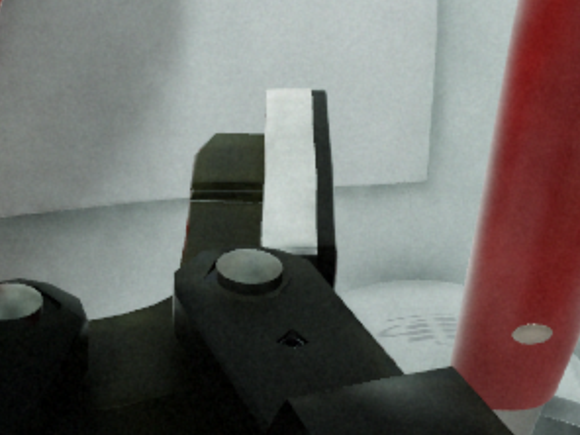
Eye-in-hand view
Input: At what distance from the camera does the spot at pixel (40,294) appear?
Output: Depth: 0.116 metres.
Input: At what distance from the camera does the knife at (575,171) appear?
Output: Depth: 0.147 metres.
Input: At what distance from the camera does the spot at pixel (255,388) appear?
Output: Depth: 0.107 metres.
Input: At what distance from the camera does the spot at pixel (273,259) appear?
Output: Depth: 0.120 metres.
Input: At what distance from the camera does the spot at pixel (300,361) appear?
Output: Depth: 0.110 metres.
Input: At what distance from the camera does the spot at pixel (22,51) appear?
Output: Depth: 0.292 metres.
